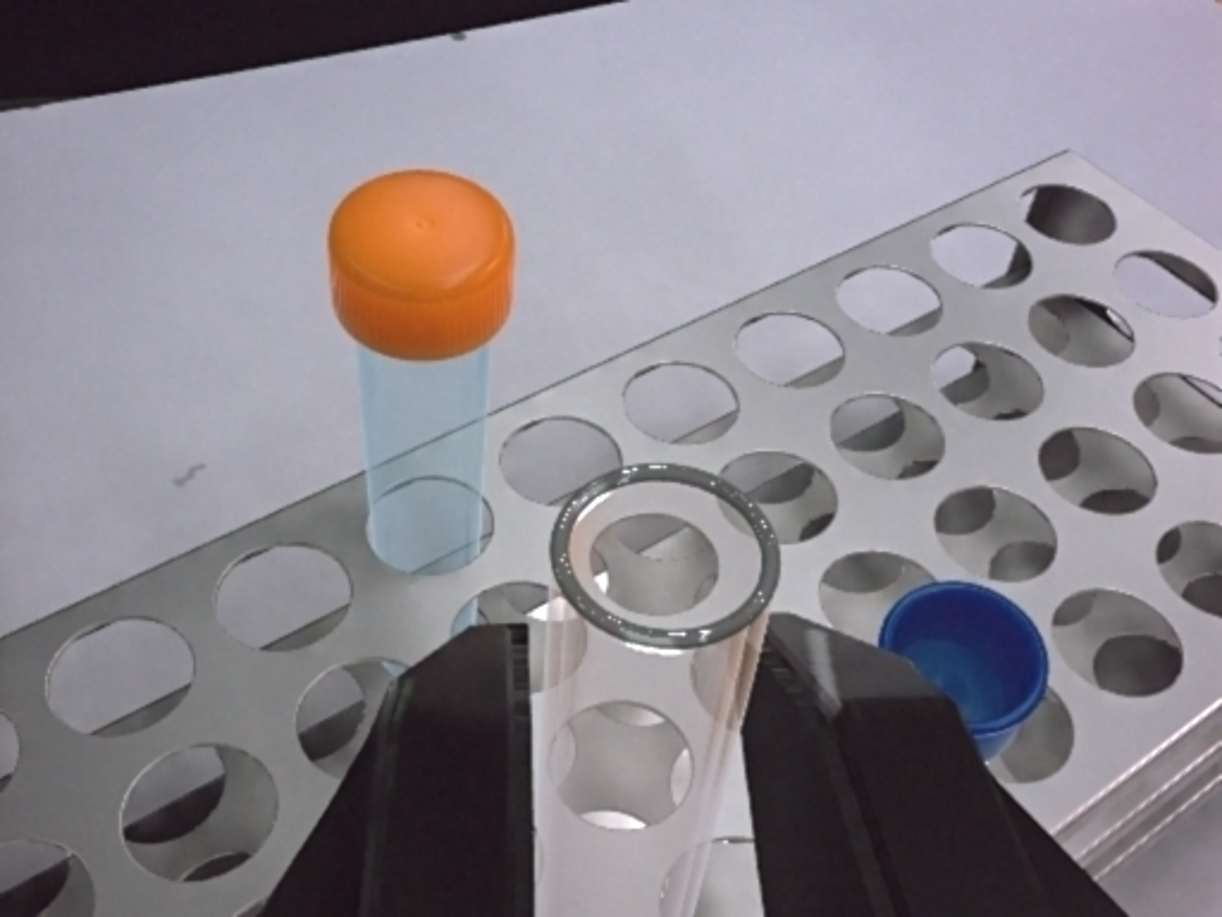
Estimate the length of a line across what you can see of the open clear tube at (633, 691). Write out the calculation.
Physical size ≈ 1.4 cm
Endpoints: (544, 687), (749, 697)
Size in the image = √((749 − 544)² + (697 − 687)²) = 205 px
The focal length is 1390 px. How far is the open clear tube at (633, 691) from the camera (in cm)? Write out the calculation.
Depth = focal length × physical size / size in the image = 1390 × 1.4 / 205 = 9.5 cm
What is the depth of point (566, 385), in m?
0.223
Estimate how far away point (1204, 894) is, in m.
0.251
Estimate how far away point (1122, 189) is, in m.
0.269
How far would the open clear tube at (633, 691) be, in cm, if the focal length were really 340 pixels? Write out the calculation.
Depth = focal length × physical size / size in the image = 340 × 1.4 / 205 = 2.3 cm
